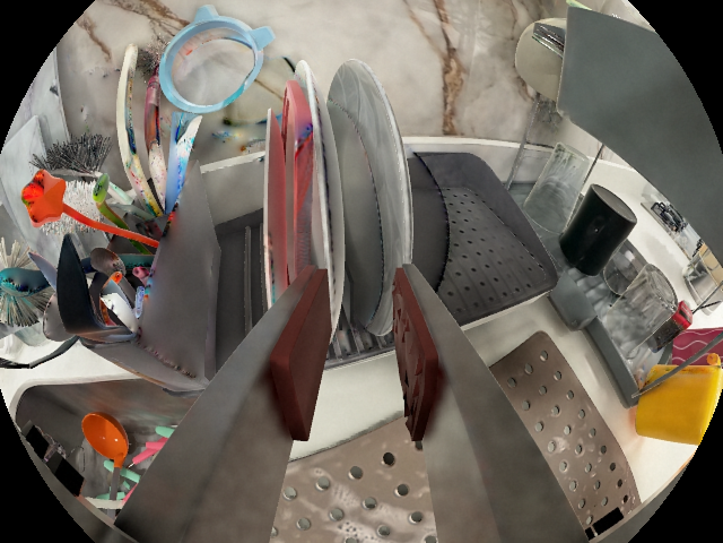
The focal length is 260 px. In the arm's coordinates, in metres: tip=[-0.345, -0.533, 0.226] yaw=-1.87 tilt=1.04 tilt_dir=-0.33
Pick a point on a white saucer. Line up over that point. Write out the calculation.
White saucer: at (278, 247)
Spot straight below the gripper: (354, 407)
Error right in the picture ≈ -0.037 m
Error up in the picture ≈ 0.039 m
Picture right, in the arm's axes = (cos(yaw), sin(yaw)) = (cos(-1.87), sin(-1.87)) = (-0.295, -0.956)
Picture up, in the arm's axes = (-sin(yaw), cos(yaw)) = (0.956, -0.295)
Move = error right × picture right + error up × picture up = -0.037 × (-0.295, -0.956) + 0.039 × (0.956, -0.295) = (0.048, 0.024) m
New position = tip + move = (-0.345, -0.533) + (0.048, 0.024) = (-0.297, -0.509) m
Length of the move = √(0.048² + 0.024²) = 0.054 m
Lined up to begin with (within 0.02 m)? 0.054 ≥ 0.02, so no
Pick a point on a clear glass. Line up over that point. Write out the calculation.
Clear glass: at (554, 192)
Spot straight below the gripper: (354, 407)
Error right in the picture ≈ 0.288 m
Error up in the picture ≈ 0.245 m
Picture right, in the arm's axes = (cos(yaw), sin(yaw)) = (cos(-1.87), sin(-1.87)) = (-0.295, -0.956)
Picture up, in the arm's axes = (-sin(yaw), cos(yaw)) = (0.956, -0.295)
Move = error right × picture right + error up × picture up = 0.288 × (-0.295, -0.956) + 0.245 × (0.956, -0.295) = (0.149, -0.348) m
New position = tip + move = (-0.345, -0.533) + (0.149, -0.348) = (-0.196, -0.881) m
Length of the move = √(0.149² + (-0.348)²) = 0.379 m
Lined up to begin with (within 0.02 m)? 0.379 ≥ 0.02, so no
